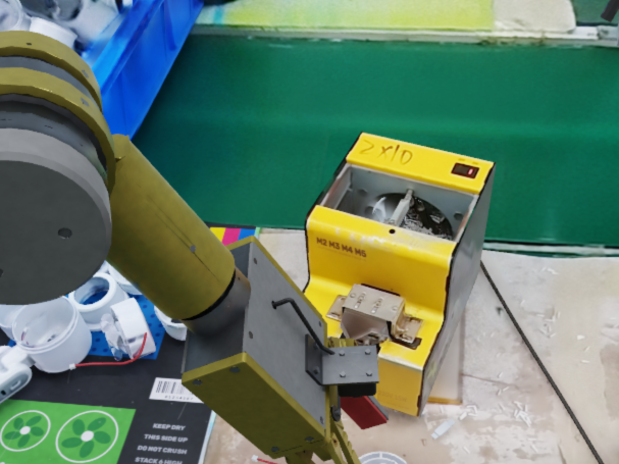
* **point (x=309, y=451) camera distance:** 18.1 inches
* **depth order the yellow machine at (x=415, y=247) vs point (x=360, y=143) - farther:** point (x=360, y=143)
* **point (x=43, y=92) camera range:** 10.6 inches
